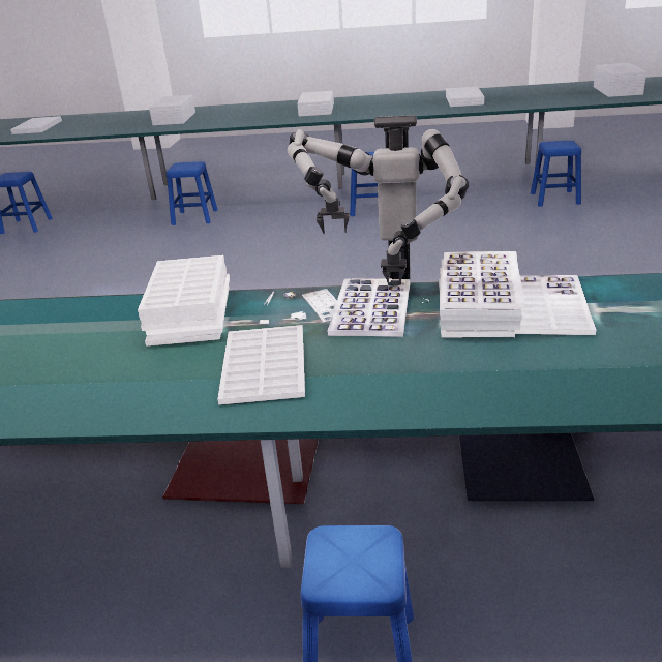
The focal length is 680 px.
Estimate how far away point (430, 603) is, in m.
2.266
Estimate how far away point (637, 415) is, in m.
2.006
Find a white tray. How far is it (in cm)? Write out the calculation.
Location: (280, 360)
Opposite edges: (222, 368), (303, 361)
Span in pixels = √((303 - 222)² + (368 - 361)²) = 81 px
Real span ≈ 28.5 cm
Distance from the camera = focal length · real span / span in pixels = 680 · 28.5 / 81 = 239.3 cm
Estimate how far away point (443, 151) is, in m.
2.785
